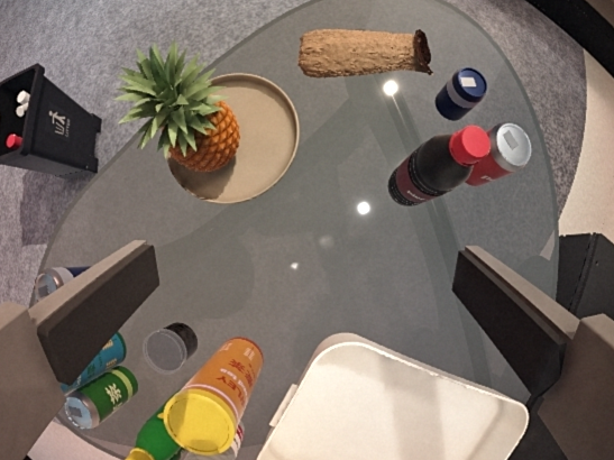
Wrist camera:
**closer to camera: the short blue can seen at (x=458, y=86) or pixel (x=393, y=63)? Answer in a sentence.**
Of the short blue can seen at (x=458, y=86) and pixel (x=393, y=63), the lower depth value goes to the short blue can seen at (x=458, y=86).

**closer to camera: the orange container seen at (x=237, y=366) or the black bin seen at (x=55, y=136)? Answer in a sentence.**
Of the orange container seen at (x=237, y=366) and the black bin seen at (x=55, y=136), the lower depth value goes to the orange container.

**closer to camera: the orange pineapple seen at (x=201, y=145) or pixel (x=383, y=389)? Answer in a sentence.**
Of the orange pineapple seen at (x=201, y=145) and pixel (x=383, y=389), the lower depth value goes to the orange pineapple seen at (x=201, y=145).

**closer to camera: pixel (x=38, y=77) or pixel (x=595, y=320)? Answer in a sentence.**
Of pixel (x=38, y=77) and pixel (x=595, y=320), the lower depth value goes to pixel (x=595, y=320).

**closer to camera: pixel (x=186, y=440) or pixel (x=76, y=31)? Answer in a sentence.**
Of pixel (x=186, y=440) and pixel (x=76, y=31), the lower depth value goes to pixel (x=186, y=440).

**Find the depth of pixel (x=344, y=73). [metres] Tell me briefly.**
Along the camera's viewing axis, pixel (x=344, y=73) is 0.436 m out.

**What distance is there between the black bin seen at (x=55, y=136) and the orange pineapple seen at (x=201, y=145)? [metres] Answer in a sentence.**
The 3D distance between the black bin seen at (x=55, y=136) and the orange pineapple seen at (x=201, y=145) comes to 0.619 m.

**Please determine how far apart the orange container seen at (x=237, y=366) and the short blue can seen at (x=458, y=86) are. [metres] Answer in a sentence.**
The straight-line distance between the orange container seen at (x=237, y=366) and the short blue can seen at (x=458, y=86) is 0.446 m.

